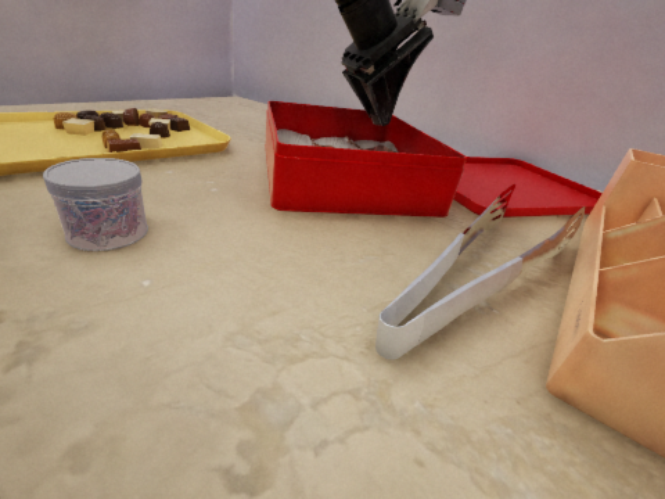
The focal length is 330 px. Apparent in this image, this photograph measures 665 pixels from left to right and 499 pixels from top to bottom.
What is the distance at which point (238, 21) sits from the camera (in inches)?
33.99

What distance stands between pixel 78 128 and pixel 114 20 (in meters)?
0.395

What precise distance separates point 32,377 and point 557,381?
0.258m

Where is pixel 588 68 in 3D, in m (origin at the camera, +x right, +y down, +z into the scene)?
(0.399, -0.284, 0.545)

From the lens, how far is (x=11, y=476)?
0.114 metres

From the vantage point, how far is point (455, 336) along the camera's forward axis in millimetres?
213

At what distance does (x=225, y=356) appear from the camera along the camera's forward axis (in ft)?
0.565

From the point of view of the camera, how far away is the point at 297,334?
0.194m

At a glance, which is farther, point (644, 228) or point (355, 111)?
point (355, 111)

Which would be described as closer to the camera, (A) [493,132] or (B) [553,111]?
(B) [553,111]

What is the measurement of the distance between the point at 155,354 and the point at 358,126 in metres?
0.474

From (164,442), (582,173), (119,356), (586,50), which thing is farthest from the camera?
(582,173)

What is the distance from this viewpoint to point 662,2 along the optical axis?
1.579 ft

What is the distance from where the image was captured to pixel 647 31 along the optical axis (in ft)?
1.634

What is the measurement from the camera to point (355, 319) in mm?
212

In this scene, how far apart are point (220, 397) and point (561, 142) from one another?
677 millimetres

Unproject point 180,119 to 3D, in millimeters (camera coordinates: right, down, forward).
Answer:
(-240, -203, 508)
